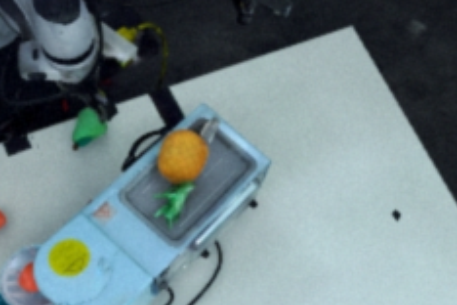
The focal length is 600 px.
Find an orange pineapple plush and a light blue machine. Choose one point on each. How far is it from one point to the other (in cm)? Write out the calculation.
Orange pineapple plush: at (180, 171), depth ≈ 104.3 cm
Light blue machine: at (125, 272), depth ≈ 101.5 cm
Difference in the image plane ≈ 19.4 cm
Depth difference = 104.3 − 101.5 = 2.8 cm
Total distance = √(difference in the image plane² + depth difference²) = √(19.4² + 2.8²) = 19.6 cm
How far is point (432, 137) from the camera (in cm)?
240.6
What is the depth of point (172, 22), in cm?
233.1
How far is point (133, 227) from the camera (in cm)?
105.1
